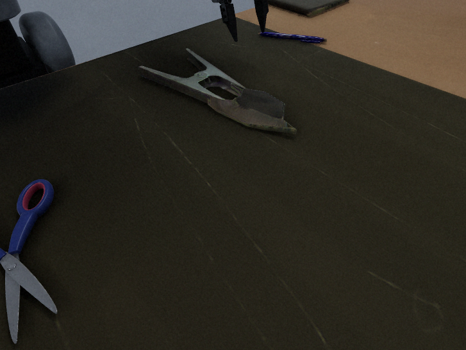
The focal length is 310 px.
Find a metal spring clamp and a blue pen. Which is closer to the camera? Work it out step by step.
Metal spring clamp: at (263, 112), depth: about 44.2 cm
Blue pen: at (304, 38), depth: about 67.3 cm
Comparison: 44.2 < 67.3
Closer: metal spring clamp
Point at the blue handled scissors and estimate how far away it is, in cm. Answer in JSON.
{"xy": [23, 228], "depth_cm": 29.9}
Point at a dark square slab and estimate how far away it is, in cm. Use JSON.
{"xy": [313, 0], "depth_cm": 84.2}
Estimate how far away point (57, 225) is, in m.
0.316
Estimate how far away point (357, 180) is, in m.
0.365
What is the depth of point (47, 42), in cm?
62.1
